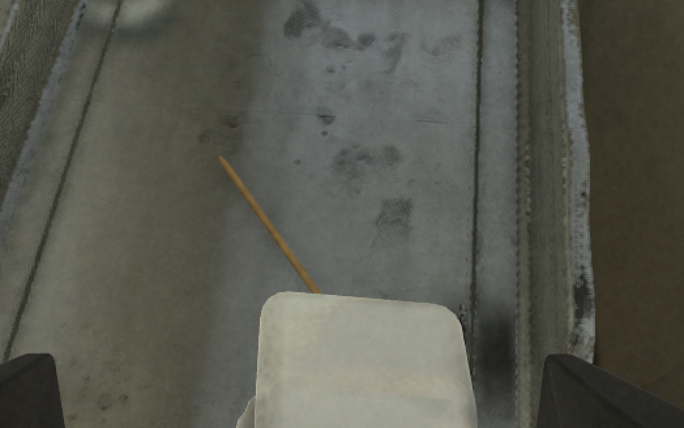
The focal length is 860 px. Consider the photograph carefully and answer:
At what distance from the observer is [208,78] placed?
39.6cm

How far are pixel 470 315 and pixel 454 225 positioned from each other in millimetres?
40

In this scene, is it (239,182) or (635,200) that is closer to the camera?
(239,182)

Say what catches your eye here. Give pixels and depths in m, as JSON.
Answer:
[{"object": "tan wooden skewer", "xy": [248, 195], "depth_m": 0.361}]

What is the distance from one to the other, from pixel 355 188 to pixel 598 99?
0.594 feet

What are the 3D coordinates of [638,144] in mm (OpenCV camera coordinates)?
(155, -37, 451)

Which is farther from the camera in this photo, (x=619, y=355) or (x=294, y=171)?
(x=619, y=355)

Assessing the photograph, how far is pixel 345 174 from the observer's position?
36.9 cm

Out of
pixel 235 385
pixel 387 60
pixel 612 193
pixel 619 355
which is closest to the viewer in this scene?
pixel 235 385

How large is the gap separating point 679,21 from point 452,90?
122mm

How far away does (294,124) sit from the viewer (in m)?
0.38

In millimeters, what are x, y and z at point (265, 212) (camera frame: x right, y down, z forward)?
(-32, -1, 360)

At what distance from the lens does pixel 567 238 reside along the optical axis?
318mm

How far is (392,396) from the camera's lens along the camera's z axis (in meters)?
0.09

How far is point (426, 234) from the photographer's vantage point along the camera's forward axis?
0.35 metres

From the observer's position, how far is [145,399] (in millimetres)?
319

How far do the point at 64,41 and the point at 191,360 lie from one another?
6.99 inches

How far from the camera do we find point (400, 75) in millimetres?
397
